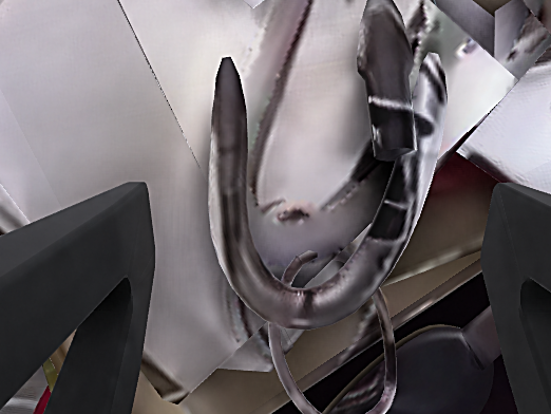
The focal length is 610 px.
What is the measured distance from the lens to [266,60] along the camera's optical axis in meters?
0.103

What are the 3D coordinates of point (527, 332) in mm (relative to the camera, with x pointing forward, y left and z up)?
(77, -31, -15)

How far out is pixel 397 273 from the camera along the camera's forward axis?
11.2 centimetres

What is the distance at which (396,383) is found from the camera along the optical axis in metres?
0.115

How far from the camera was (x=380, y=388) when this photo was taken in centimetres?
11.4

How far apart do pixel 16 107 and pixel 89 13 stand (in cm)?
2.1

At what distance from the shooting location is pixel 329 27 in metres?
0.101

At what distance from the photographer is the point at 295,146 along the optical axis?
0.340 feet

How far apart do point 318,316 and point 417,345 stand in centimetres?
2.7

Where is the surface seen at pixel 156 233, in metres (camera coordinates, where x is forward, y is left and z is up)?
(0.108, 0.021, -0.005)

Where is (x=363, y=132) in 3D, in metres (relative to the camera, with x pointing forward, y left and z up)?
(0.103, -0.015, 0.013)

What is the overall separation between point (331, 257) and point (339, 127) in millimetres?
22

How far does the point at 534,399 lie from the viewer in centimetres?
7.6

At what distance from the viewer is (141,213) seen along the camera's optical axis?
0.084 meters

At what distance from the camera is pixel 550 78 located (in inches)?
3.88
